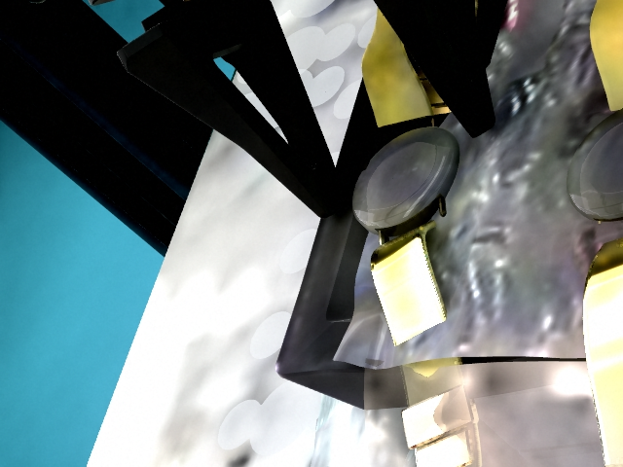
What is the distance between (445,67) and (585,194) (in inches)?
2.21

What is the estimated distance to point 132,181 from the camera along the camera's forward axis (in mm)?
1230

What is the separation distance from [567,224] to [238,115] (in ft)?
0.35

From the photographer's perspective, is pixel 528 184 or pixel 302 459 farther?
pixel 302 459

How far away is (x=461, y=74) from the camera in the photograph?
1.542 ft

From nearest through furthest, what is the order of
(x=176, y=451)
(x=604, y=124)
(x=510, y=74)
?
(x=604, y=124)
(x=510, y=74)
(x=176, y=451)

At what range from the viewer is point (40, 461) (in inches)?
86.50

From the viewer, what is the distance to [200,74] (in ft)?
1.58

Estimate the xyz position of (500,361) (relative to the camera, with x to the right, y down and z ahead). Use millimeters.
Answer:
(50, 34, 442)

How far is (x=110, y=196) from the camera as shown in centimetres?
121.1

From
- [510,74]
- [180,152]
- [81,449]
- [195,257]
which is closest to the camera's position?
[510,74]

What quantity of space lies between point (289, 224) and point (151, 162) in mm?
472

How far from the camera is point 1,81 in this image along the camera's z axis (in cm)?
114.4

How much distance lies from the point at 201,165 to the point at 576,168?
1.341ft

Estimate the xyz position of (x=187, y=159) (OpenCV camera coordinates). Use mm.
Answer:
(-93, -56, 1241)

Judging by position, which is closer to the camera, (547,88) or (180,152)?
(547,88)

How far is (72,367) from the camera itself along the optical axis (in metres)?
2.29

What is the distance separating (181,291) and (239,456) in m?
0.13

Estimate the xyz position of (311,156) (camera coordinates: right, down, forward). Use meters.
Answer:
(0.000, -0.024, 0.509)

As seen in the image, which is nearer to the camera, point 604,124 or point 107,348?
point 604,124

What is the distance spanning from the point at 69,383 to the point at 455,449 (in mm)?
1862

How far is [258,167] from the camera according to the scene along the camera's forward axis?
802 millimetres

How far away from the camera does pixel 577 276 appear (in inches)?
16.81
